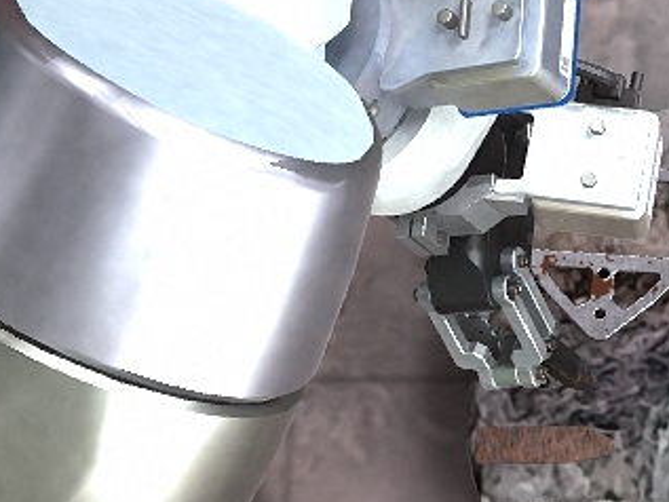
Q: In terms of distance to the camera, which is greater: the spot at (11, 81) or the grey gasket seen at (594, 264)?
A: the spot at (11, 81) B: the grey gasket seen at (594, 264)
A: B: the grey gasket seen at (594, 264)
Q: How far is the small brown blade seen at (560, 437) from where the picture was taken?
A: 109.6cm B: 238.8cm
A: A: 109.6cm
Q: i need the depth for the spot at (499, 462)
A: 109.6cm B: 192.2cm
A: A: 109.6cm
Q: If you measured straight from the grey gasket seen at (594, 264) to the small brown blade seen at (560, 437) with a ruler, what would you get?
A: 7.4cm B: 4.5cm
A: A: 7.4cm
